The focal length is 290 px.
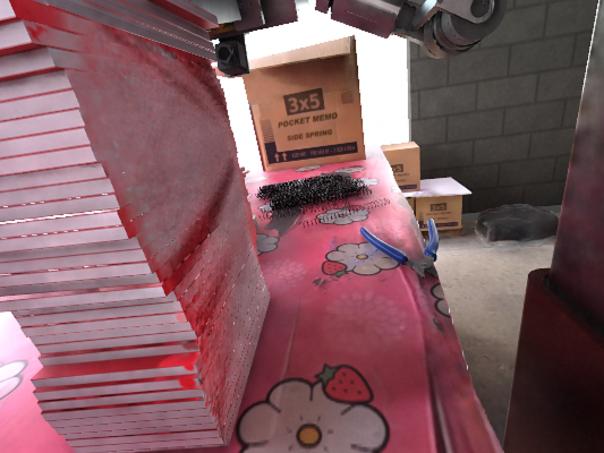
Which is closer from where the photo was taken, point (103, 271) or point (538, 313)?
point (103, 271)

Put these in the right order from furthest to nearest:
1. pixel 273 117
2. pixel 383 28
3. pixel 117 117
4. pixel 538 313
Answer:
pixel 273 117 > pixel 383 28 > pixel 538 313 > pixel 117 117

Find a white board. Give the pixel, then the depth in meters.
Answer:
(456, 189), 1.850 meters

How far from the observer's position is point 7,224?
116 millimetres

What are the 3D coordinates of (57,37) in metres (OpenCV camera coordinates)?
(-0.074, -0.058, 0.093)

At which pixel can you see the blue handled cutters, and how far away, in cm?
(431,253), 27.9 cm

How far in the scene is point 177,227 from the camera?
0.142 meters

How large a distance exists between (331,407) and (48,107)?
183 mm

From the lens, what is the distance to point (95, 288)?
0.427 feet

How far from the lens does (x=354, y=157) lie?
831 millimetres

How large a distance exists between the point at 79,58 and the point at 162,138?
0.042 meters

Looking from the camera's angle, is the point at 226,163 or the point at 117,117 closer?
the point at 117,117

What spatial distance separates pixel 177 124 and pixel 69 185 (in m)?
0.059

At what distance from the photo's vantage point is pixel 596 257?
0.150 meters

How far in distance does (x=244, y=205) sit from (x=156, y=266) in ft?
0.373

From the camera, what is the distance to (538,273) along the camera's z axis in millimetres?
204

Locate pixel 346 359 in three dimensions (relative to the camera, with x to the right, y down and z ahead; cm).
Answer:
(2.9, 8.8, 19.2)

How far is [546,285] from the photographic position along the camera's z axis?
19.6 centimetres

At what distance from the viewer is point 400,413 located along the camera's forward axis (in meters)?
0.153

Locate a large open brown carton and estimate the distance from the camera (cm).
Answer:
(321, 103), 78.2 cm

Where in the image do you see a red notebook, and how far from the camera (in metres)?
(204,20), 0.176 metres
